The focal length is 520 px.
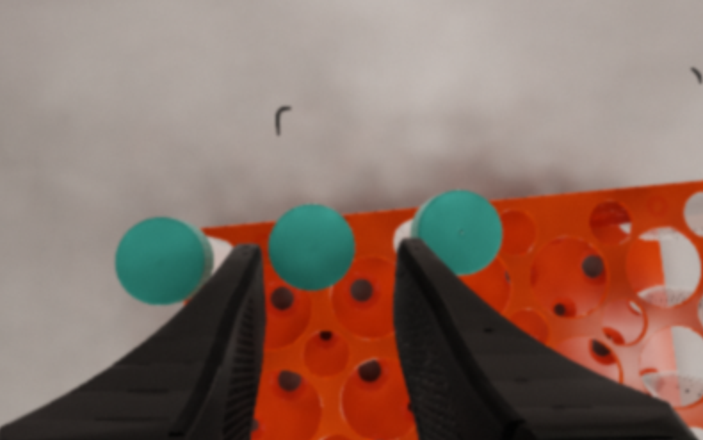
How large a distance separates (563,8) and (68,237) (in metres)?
0.262

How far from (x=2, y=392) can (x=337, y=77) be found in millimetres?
211

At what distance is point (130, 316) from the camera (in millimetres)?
235

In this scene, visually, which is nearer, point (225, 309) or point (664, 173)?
point (225, 309)

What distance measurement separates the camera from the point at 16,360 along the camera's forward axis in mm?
231

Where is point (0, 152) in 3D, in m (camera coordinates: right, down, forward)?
(-0.163, -0.031, 0.238)

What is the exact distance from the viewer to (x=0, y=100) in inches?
9.46

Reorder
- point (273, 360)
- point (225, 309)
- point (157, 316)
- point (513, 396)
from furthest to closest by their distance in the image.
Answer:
1. point (157, 316)
2. point (273, 360)
3. point (225, 309)
4. point (513, 396)

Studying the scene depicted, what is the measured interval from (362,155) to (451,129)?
0.045 m

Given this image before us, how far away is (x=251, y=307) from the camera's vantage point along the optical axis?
10.2cm

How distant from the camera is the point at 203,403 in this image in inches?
2.39

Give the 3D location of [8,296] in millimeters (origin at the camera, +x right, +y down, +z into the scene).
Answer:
(-157, 35, 233)

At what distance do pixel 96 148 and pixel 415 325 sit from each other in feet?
0.651

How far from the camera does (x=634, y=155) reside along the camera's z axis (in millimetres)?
254

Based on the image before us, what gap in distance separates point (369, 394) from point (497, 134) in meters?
0.137

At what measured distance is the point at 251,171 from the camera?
0.799 ft

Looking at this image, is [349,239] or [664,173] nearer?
[349,239]

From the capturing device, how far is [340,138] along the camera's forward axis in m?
0.247

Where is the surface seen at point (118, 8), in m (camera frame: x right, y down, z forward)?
(-0.111, -0.101, 0.247)

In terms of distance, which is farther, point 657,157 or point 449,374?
point 657,157

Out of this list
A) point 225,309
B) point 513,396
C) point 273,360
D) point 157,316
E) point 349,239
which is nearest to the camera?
point 513,396

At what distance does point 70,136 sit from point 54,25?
54mm

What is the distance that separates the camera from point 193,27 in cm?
24.8
